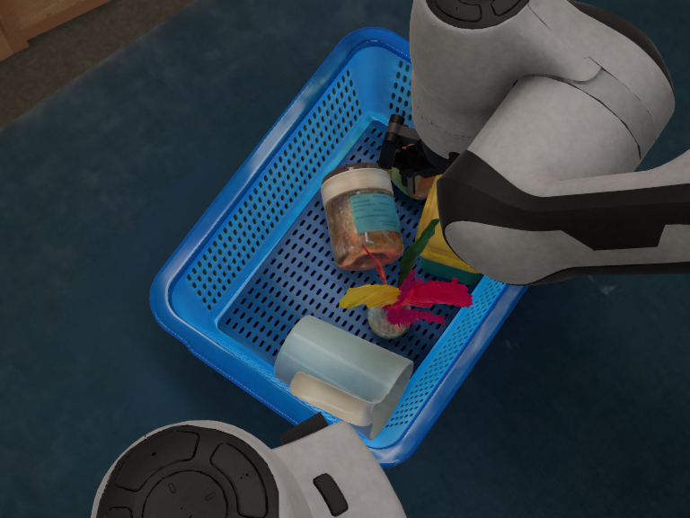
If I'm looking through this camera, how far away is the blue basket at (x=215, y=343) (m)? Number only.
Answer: 1.002
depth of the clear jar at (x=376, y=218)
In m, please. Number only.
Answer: 1.075
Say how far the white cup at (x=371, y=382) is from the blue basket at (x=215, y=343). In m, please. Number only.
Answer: 0.138
